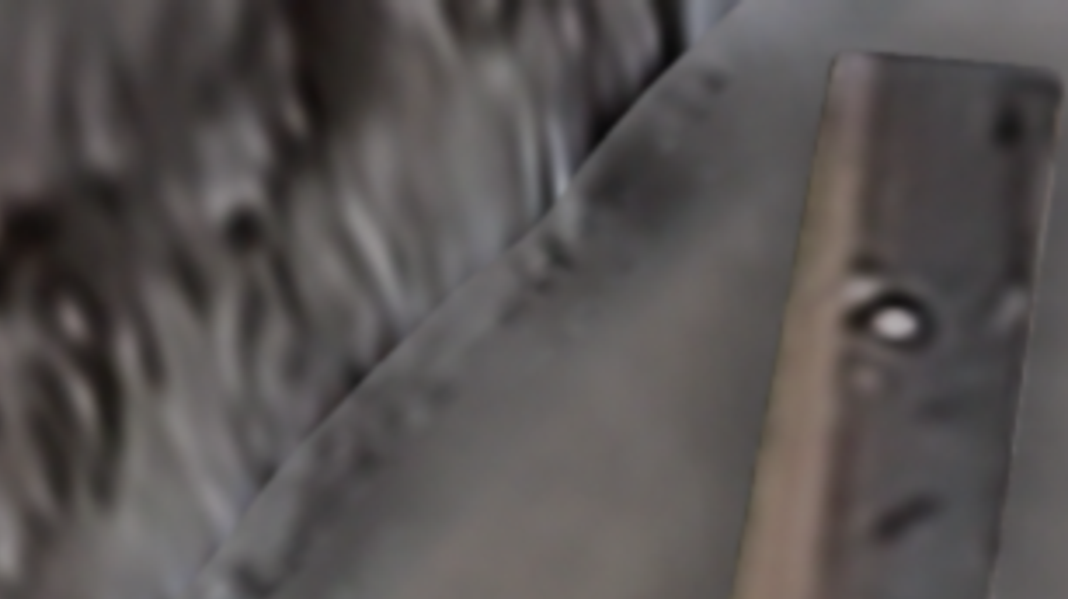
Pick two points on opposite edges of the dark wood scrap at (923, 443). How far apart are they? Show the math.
True span ≈ 3.0 cm
Endpoints: (762, 420), (1012, 456)
Span in pixels = sqrt((1012 - 762)^2 + (456 - 420)^2) = 253 px
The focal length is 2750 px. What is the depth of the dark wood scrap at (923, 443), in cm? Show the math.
Depth = focal length * true span / span in pixels = 2750 * 3.0 / 253 = 32.6 cm
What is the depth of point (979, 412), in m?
0.330
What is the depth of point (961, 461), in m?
0.327
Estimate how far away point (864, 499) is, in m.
0.327
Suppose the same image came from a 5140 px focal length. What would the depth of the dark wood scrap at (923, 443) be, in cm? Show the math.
Depth = focal length * true span / span in pixels = 5140 * 3.0 / 253 = 60.9 cm
